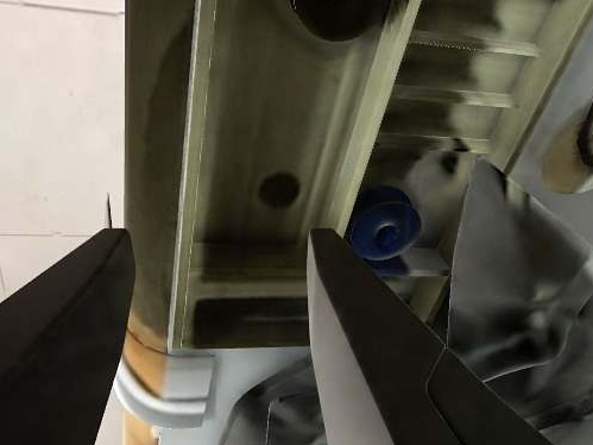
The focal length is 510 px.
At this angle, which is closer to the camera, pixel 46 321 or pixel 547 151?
pixel 46 321

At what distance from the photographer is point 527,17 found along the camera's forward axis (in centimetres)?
12.7

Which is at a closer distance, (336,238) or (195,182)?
(336,238)

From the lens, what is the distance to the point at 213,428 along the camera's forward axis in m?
0.221

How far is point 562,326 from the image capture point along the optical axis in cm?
16.0

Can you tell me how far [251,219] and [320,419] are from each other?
2.82 inches

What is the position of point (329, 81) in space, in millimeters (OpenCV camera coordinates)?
(8, -35, 127)

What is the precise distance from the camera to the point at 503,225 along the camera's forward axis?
0.126 meters

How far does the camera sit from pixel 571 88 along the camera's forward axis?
0.485ft

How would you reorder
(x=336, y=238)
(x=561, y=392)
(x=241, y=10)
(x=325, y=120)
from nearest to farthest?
(x=336, y=238), (x=241, y=10), (x=325, y=120), (x=561, y=392)

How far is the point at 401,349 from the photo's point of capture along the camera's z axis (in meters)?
0.058

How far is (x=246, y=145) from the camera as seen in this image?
13.3 cm

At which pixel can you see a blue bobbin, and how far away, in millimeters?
[386, 213], 146 millimeters

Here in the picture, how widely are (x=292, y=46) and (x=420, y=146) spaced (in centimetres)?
4.4

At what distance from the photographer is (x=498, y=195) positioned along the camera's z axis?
0.395ft

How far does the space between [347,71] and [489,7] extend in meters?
0.036

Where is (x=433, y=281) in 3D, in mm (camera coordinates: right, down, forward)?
(45, 20, 173)

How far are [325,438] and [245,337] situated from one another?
0.049 metres
